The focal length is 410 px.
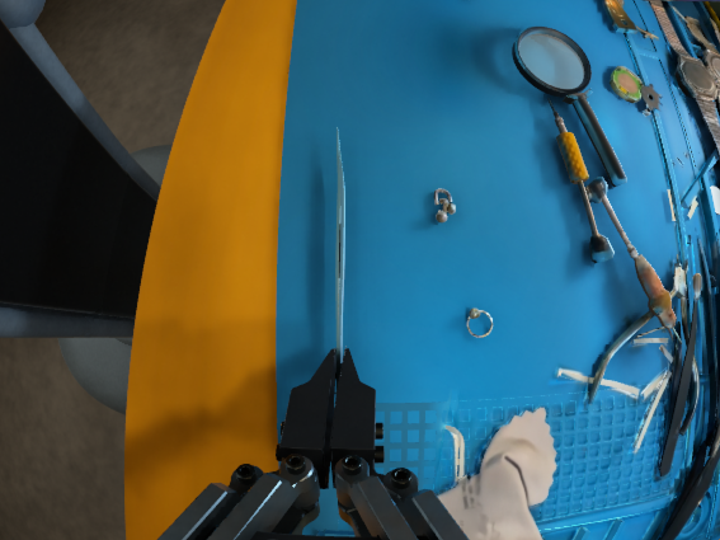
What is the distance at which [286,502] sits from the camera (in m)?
0.090

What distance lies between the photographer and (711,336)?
0.567 feet

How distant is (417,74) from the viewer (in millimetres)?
213

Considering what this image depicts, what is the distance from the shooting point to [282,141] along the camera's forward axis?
0.209 metres

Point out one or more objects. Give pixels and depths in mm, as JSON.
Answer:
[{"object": "black magnifying glass", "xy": [556, 56], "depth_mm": 202}, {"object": "yellow precision screwdriver", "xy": [579, 173], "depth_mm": 190}]

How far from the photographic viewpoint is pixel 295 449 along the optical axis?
10.6cm

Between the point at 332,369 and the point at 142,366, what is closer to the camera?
the point at 332,369

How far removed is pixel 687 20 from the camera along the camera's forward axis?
0.224m

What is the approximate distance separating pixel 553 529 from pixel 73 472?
1229 mm

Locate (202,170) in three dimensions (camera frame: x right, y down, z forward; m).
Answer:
(-0.085, -0.054, 0.207)

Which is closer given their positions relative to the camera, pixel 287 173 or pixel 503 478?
pixel 503 478

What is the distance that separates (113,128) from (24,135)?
105.0 centimetres

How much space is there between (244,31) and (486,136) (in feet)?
0.537

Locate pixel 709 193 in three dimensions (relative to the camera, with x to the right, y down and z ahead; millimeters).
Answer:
(221, -51, 192)

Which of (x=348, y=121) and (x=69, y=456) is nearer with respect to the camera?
(x=348, y=121)

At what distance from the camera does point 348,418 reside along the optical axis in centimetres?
11.7

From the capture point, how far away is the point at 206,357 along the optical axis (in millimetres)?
190

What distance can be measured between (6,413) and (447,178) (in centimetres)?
142.5
